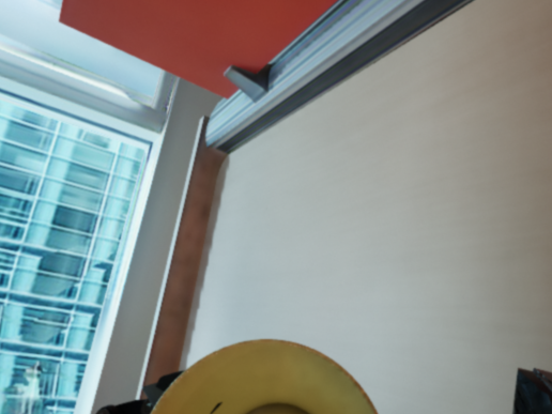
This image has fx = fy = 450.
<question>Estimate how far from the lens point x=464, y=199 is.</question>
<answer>407 mm</answer>
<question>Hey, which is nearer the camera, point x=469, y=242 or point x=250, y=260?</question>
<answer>point x=469, y=242</answer>
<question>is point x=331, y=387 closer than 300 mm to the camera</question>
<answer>yes</answer>
